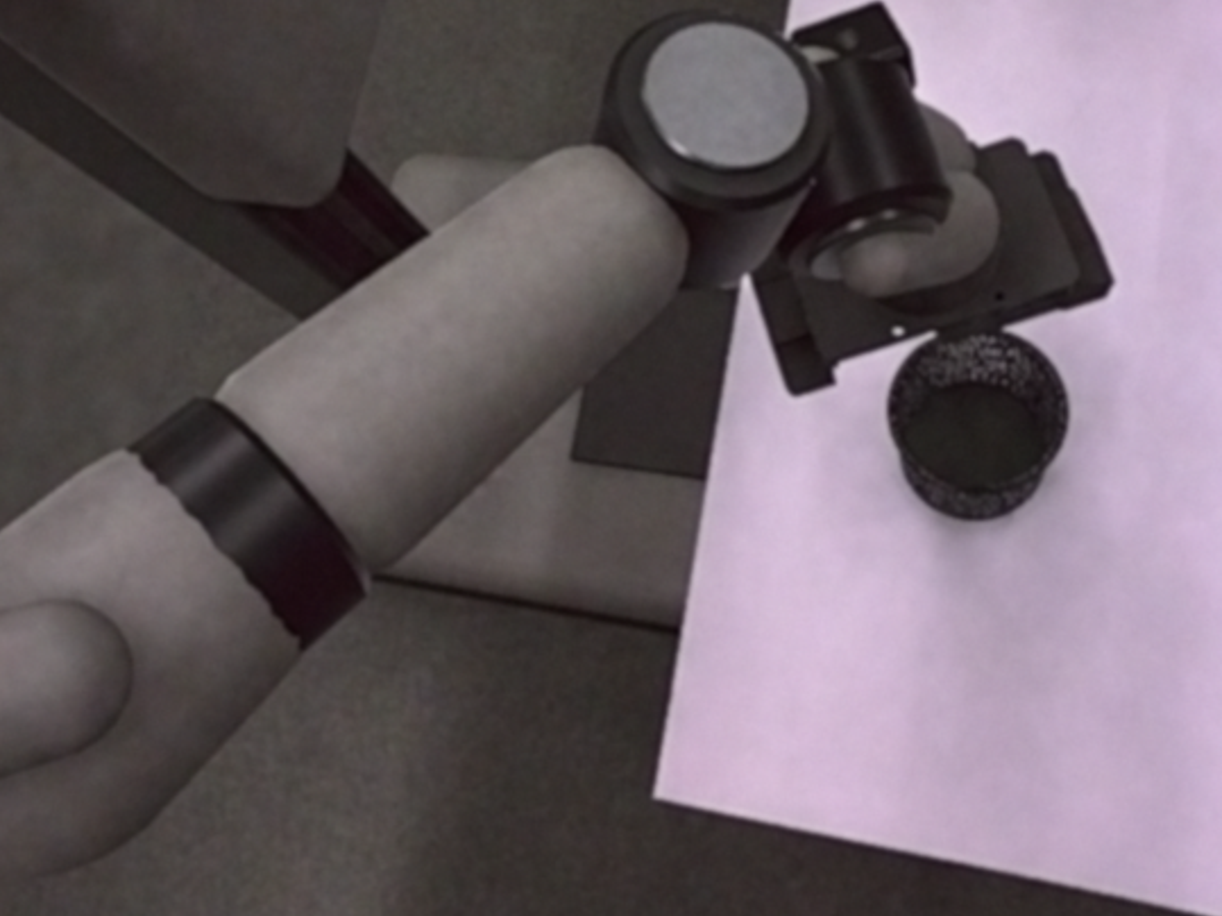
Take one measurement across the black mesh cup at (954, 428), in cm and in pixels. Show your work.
Physical size ≈ 8.9 cm
Opposite edges: (891, 435), (1069, 417)
Size in the image = √((1069 - 891)² + (435 - 417)²) = 179 px
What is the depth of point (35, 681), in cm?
23.4
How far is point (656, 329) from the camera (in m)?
1.269
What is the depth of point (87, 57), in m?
0.567
